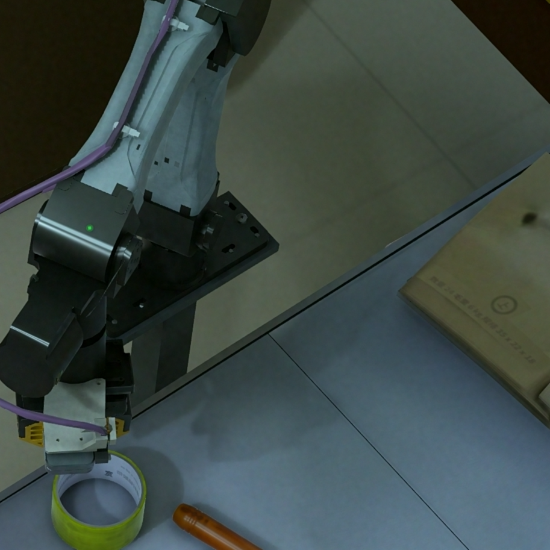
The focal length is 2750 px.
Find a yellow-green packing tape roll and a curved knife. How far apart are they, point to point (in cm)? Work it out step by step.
Yellow-green packing tape roll: at (122, 467), depth ≈ 252.5 cm
Curved knife: at (181, 515), depth ≈ 251.2 cm
Difference in the image plane ≈ 6.9 cm
Depth difference = 252.5 - 251.2 = 1.3 cm
Distance = √(difference in the image plane² + depth difference²) = √(6.9² + 1.3²) = 7.0 cm
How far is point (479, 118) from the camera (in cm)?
384.2
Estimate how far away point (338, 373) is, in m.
2.64
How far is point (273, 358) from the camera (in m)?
2.64
